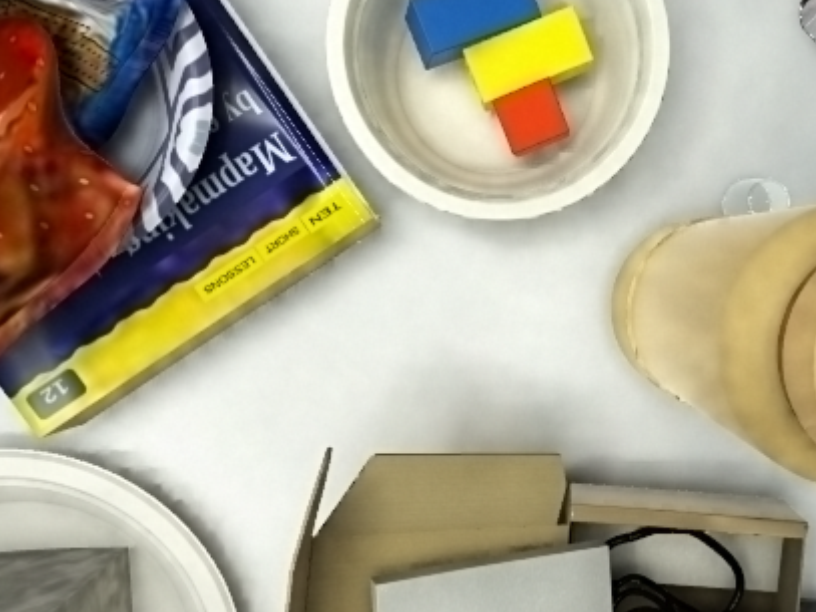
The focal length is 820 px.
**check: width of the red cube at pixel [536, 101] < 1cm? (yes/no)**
No.

